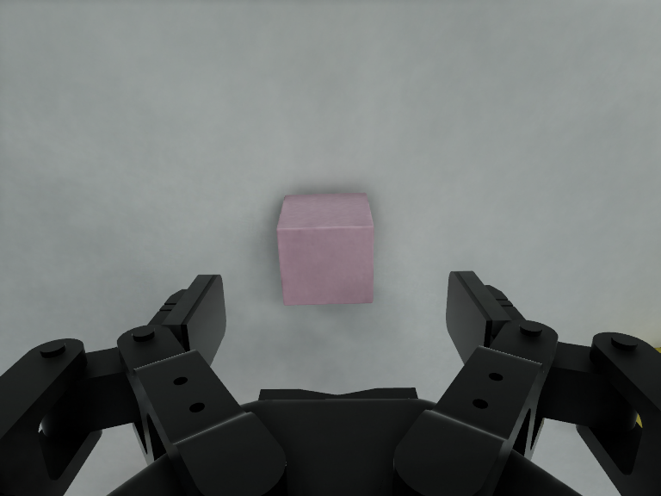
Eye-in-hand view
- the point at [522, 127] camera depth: 181 millimetres.
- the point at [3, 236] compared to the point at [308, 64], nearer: The point at [308, 64].
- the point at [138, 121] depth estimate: 179 millimetres.
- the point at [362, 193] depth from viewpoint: 191 millimetres.
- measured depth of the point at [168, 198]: 194 millimetres.
